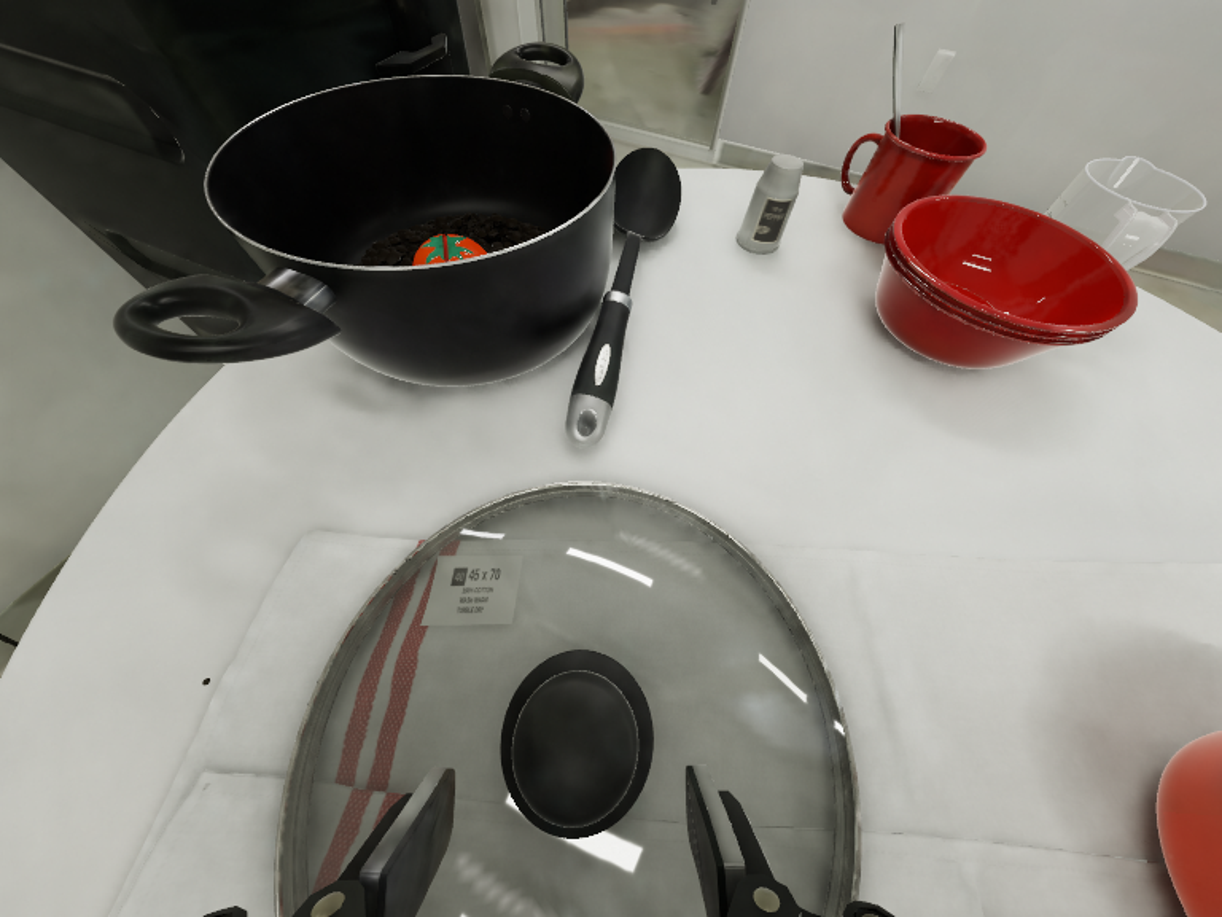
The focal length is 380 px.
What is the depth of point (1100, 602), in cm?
22.1
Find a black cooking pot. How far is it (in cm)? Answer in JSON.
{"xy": [489, 139], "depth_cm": 33.2}
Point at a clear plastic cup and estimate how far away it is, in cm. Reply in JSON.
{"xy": [1143, 214], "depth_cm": 28.4}
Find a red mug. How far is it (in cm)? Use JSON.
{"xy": [922, 139], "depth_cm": 37.6}
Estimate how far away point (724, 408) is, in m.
0.28
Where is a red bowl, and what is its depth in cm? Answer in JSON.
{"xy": [1042, 285], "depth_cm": 31.0}
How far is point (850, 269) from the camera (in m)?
0.37
